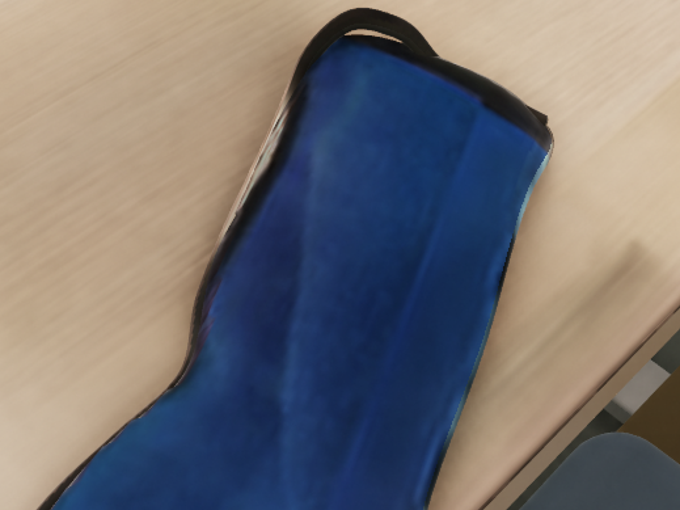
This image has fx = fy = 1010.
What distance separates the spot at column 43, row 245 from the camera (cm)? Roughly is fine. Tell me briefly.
29 cm from the camera.
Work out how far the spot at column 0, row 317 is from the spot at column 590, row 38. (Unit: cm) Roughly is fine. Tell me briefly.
Estimated: 22 cm.
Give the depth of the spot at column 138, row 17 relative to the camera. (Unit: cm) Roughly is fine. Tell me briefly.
Roughly 35 cm from the viewpoint.
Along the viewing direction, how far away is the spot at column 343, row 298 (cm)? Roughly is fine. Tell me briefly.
The depth is 27 cm.
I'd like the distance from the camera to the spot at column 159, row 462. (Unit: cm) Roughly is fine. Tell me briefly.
I'd estimate 23 cm.
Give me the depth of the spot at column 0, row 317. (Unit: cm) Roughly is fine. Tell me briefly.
That's 27 cm.
